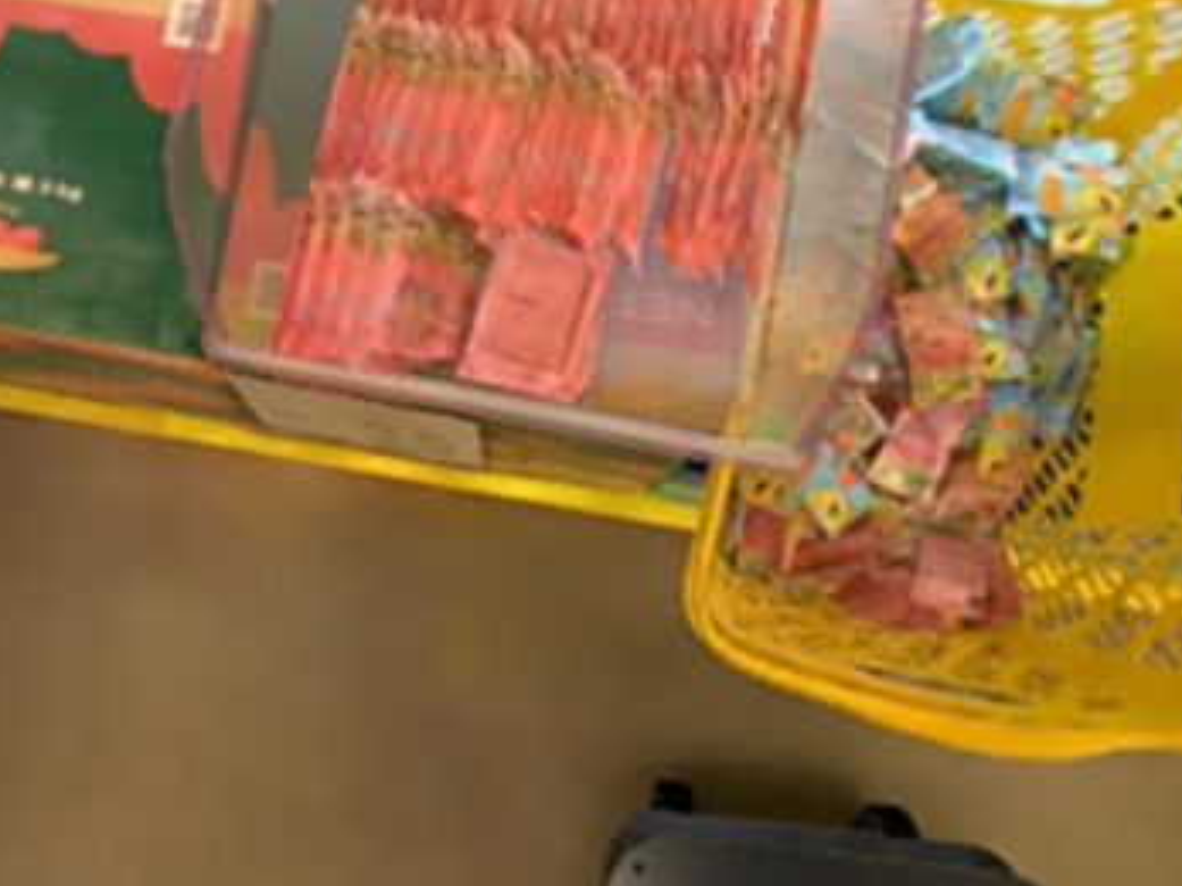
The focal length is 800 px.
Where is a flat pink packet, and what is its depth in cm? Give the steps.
Position in the image: (522, 287)
Edge pixels: (504, 388), (546, 235)
Span in pixels = sqrt((546 - 504)**2 + (388 - 235)**2) = 159 px
Physical span ~ 8.0 cm
Depth = focal length * physical span / span in pixels = 800 * 8.0 / 159 = 40.3 cm
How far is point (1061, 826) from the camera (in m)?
1.249
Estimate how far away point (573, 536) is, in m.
1.309
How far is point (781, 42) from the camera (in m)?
0.391
